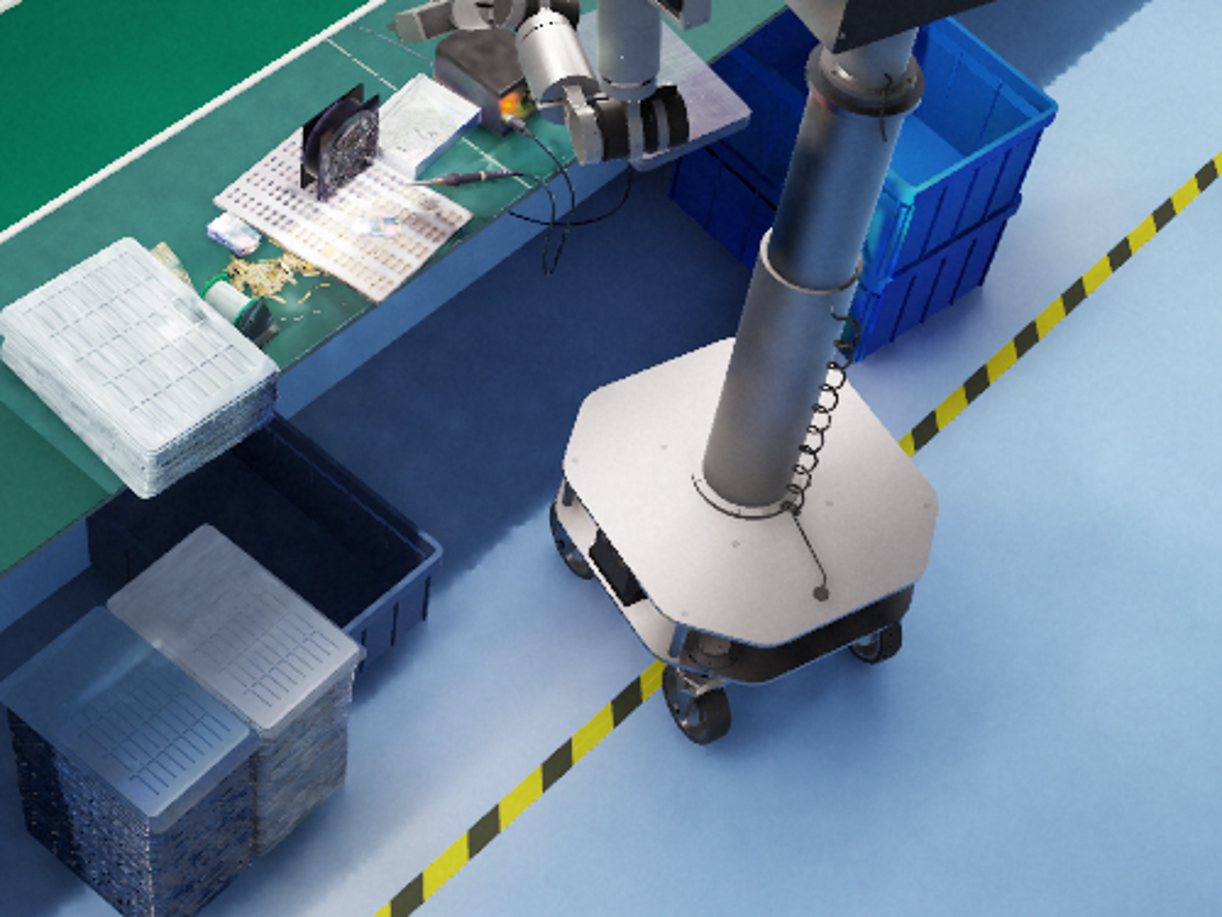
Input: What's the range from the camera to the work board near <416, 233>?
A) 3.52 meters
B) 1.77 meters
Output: A
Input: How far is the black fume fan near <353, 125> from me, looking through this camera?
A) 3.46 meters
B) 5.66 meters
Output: A
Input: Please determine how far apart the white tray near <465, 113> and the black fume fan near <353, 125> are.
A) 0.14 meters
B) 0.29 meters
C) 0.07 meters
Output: B
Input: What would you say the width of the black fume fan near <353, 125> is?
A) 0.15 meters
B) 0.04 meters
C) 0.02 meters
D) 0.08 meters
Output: A
